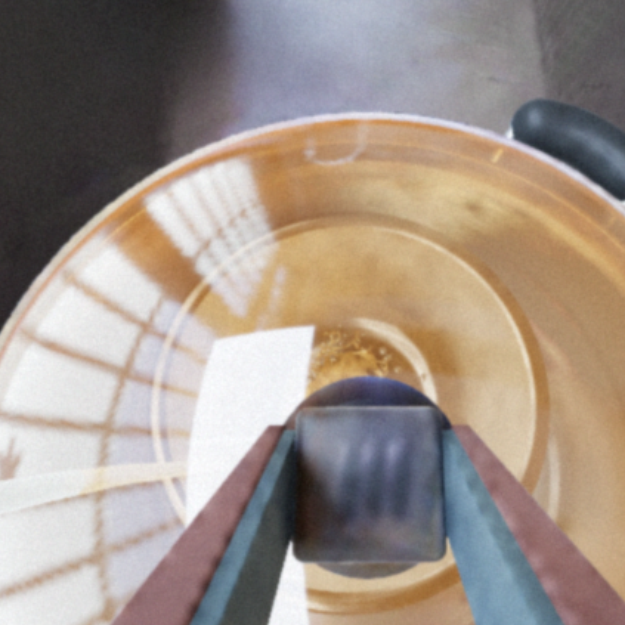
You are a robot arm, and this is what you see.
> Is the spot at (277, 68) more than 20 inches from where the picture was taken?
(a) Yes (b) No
b
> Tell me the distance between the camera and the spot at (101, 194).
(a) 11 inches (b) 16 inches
a
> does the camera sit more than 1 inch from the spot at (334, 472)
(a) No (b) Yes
b
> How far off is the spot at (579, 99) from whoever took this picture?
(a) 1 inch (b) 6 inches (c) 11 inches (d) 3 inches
c
